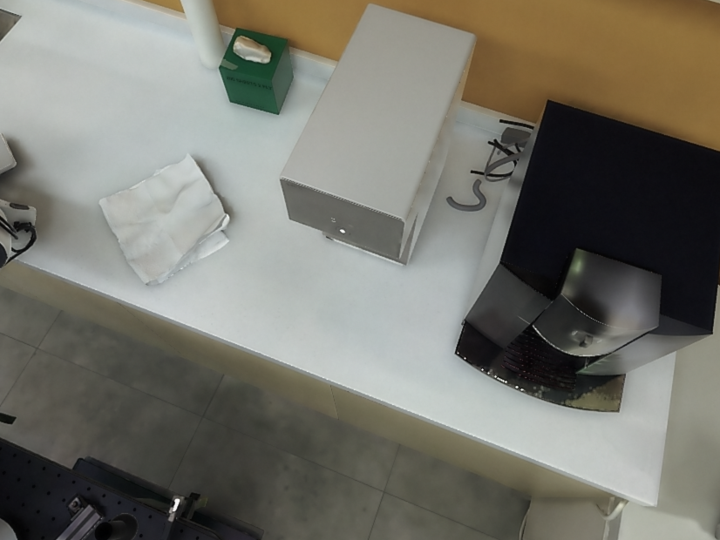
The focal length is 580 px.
Operator: How far back from the lens is the white towel @ (162, 232) in centimetres? Just the number.
Robot: 111.9
Operator: How far away from the viewer does the white paper roll @ (193, 0) sit in centimetres? Just the number.
Robot: 107.9
Operator: Is the separation between the green tissue box @ (238, 73) and the camera under 200 centimetres? (yes/no)
Robot: yes
Operator: Quick one: depth of the black coffee machine @ (628, 267) in centimetres? Just the number.
Robot: 74.0
Operator: Length of the straight line joining the white towel @ (162, 232) and the white paper roll @ (193, 0) in centimetres? Just the number.
Robot: 45.0
